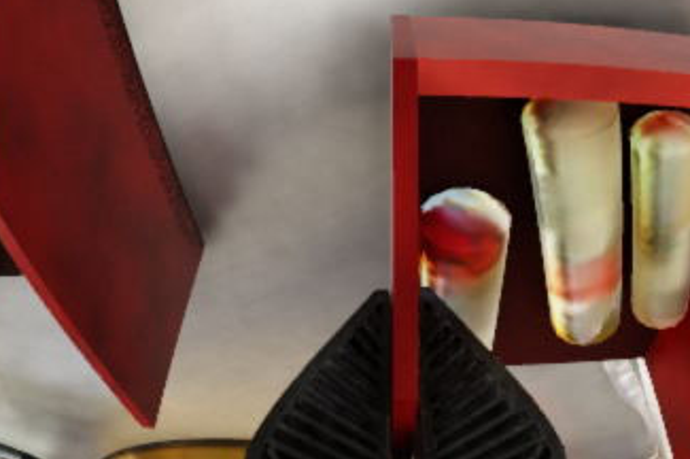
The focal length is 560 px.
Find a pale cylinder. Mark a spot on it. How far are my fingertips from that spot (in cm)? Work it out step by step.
Where the fingertips would meet: at (400, 329), depth ≈ 12.5 cm
Pale cylinder: at (570, 217), depth ≈ 11.8 cm
Ahead = object depth − fingertip depth = 11.8 − 12.5 = -0.7 cm
Right of the fingertips ≈ 3.7 cm
Down from the fingertips ≈ -2.5 cm
Straight-line distance = √(ahead² + right² + down²) = √((-0.7)² + 3.7² + (-2.5)²) = 4.5 cm
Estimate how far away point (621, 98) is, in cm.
9.3
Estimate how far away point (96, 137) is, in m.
0.125
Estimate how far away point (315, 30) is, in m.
0.143
